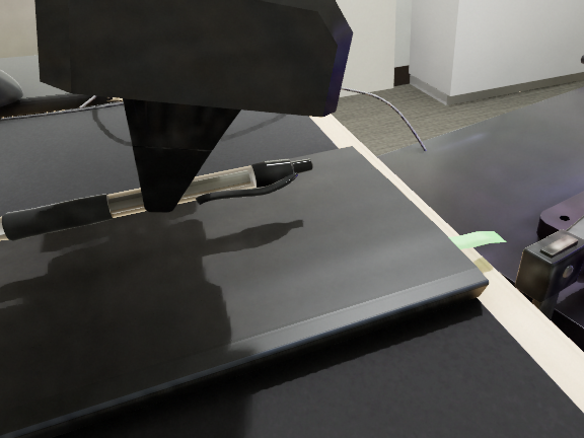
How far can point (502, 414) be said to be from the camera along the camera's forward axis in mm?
155

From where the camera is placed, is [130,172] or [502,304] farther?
[130,172]

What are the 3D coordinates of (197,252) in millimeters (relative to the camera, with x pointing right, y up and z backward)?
(-41, -15, -219)

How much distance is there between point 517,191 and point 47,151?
0.33m

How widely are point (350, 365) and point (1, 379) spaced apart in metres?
0.12

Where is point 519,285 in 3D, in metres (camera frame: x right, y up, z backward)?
(0.103, -0.030, -0.215)

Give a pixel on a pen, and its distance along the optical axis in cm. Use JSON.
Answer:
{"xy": [75, 217], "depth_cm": 20.2}

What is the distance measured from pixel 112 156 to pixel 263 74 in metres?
0.27

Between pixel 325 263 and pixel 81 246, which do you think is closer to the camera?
pixel 325 263

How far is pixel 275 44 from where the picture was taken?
0.328ft

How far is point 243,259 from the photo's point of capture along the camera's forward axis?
8.35 inches

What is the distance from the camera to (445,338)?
184 mm

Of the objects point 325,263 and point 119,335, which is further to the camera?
point 325,263

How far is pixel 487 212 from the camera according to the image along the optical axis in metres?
0.31

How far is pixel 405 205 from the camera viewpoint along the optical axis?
0.24 metres

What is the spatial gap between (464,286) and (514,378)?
38 mm

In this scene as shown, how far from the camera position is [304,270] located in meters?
0.20

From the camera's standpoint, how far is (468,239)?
8.59 inches
